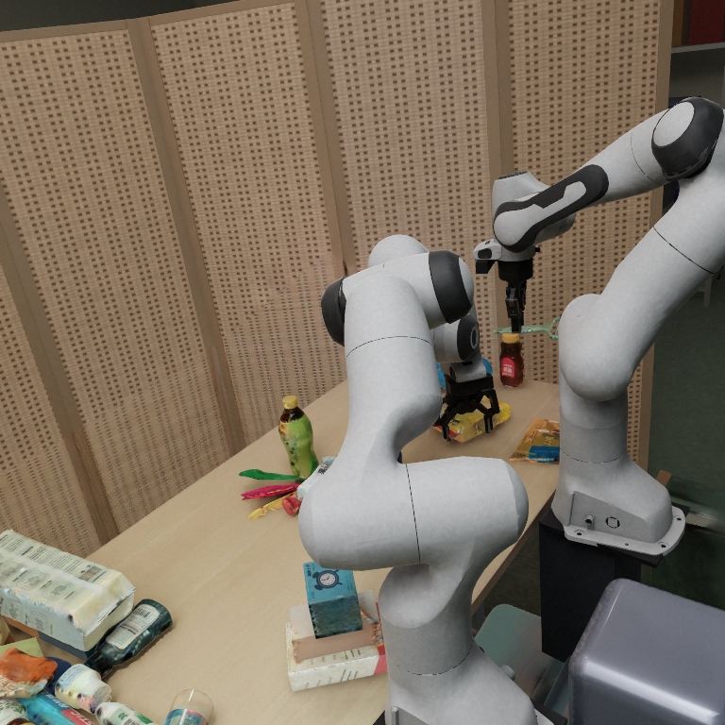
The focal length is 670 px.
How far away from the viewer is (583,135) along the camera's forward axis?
184.1 centimetres

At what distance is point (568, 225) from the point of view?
4.381ft

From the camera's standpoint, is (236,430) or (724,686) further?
(236,430)

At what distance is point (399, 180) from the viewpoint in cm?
190.2

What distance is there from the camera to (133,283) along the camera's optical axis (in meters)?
2.046

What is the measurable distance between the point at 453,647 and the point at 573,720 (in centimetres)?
31.5

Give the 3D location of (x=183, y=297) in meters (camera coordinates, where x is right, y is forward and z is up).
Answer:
(-0.573, 2.149, 0.207)

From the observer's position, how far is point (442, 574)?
2.406 ft

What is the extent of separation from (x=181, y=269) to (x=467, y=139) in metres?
0.958

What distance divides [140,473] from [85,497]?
0.600 feet

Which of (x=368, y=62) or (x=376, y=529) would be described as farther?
(x=368, y=62)

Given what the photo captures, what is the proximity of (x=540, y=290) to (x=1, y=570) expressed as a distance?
1561 millimetres

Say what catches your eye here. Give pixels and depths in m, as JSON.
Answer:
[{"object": "white bottle", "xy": [63, 688], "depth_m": 0.958}, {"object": "blue box", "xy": [327, 598], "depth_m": 0.914}, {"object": "white tissue pack", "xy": [41, 585], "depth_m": 1.034}, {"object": "orange white bag", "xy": [30, 675], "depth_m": 0.956}, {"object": "orange snack bag", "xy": [545, 446], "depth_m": 1.384}, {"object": "food box", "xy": [307, 669], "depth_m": 0.944}]

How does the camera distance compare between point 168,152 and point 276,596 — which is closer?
point 276,596

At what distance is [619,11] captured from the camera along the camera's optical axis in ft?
5.637

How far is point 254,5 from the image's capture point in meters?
1.760

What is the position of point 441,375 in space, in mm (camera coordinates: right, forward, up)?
(197, 1675, -32)

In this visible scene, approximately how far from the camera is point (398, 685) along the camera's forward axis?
81.9 cm
